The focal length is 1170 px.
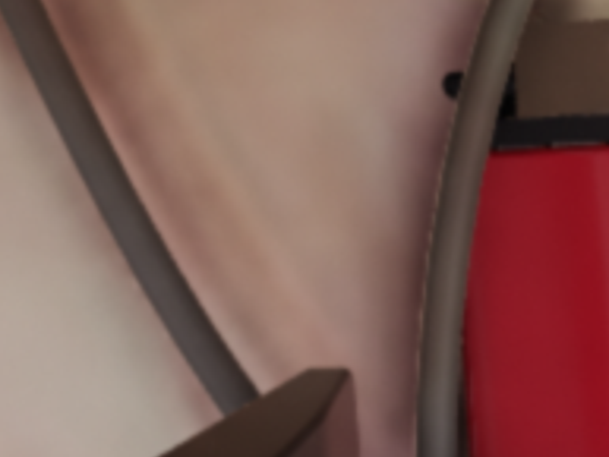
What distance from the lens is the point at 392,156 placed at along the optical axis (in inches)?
6.68

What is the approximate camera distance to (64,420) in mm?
179

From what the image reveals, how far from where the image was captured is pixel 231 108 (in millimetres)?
175

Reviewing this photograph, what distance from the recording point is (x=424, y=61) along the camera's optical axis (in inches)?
6.66

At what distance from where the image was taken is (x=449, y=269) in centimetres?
15.3

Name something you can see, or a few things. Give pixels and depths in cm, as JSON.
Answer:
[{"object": "red lighter", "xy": [534, 357], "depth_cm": 15.2}]

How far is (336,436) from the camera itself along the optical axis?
0.330 feet

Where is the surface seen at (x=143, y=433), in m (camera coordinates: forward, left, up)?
(0.176, 0.022, -0.030)

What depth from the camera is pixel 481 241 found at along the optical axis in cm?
15.5

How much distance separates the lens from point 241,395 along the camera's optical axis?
5.97 inches
